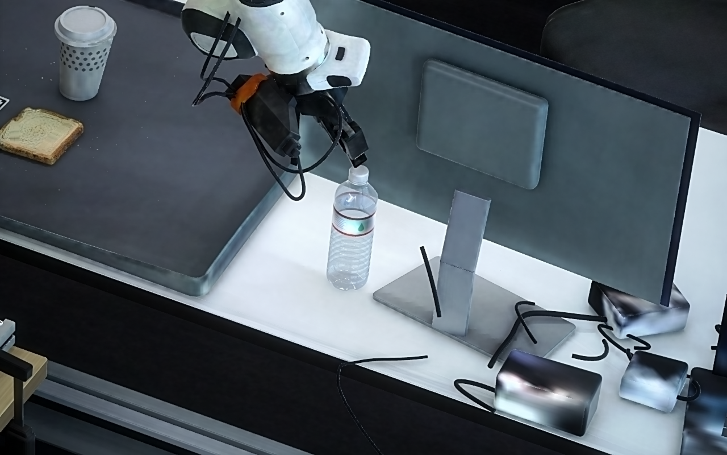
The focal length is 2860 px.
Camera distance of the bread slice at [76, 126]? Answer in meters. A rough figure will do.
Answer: about 4.2 meters
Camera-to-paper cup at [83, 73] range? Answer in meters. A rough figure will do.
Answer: about 4.2 meters
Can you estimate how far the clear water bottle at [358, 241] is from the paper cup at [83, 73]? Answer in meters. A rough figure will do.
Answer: about 0.6 meters
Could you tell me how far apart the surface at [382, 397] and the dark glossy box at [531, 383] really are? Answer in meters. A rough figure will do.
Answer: about 1.2 meters
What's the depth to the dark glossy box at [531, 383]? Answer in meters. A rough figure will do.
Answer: about 3.8 meters
